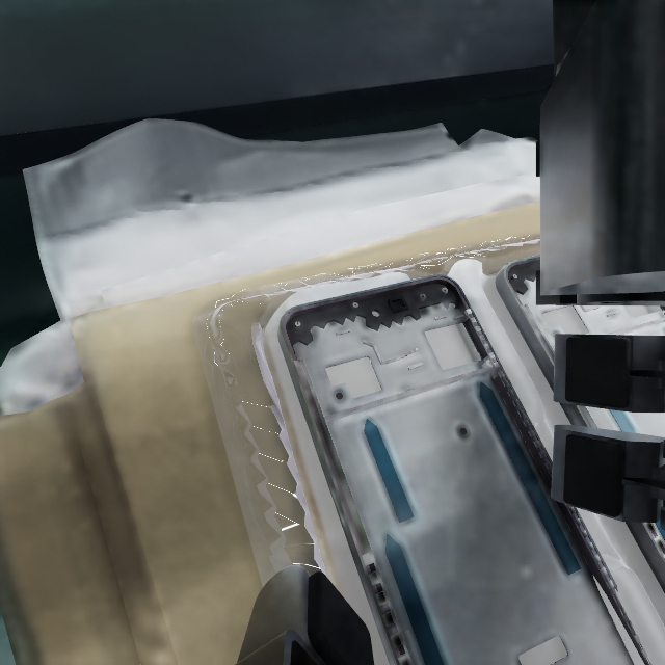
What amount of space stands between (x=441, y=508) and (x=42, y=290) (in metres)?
0.370

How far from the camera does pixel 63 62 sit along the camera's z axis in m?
0.513

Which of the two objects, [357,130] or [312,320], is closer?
[312,320]

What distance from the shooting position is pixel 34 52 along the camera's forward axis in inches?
20.14

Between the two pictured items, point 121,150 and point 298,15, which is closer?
point 121,150

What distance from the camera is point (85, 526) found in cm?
14.2

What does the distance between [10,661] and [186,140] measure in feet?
1.031

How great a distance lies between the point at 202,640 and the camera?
134 millimetres

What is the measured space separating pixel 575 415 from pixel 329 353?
94mm

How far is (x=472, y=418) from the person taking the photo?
177 millimetres

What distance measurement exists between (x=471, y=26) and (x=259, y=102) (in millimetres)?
372

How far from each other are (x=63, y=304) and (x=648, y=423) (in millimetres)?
240

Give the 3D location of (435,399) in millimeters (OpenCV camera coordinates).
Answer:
(37, 24, 178)

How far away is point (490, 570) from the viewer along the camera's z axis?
15.5 cm

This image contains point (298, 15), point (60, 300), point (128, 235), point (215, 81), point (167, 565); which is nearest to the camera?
point (167, 565)

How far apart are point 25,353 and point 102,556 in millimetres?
88

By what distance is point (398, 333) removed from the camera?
7.37 inches

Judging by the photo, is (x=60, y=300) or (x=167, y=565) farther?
(x=60, y=300)

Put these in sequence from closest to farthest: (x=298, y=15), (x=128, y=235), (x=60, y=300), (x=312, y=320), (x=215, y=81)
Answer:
1. (x=312, y=320)
2. (x=60, y=300)
3. (x=128, y=235)
4. (x=215, y=81)
5. (x=298, y=15)

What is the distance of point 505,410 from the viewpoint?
0.181 metres

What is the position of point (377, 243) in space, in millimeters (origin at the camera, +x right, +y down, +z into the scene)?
(19, -38, 211)

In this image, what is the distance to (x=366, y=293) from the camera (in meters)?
0.187

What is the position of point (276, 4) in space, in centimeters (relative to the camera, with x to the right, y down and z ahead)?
(-7.2, -42.5, 63.5)
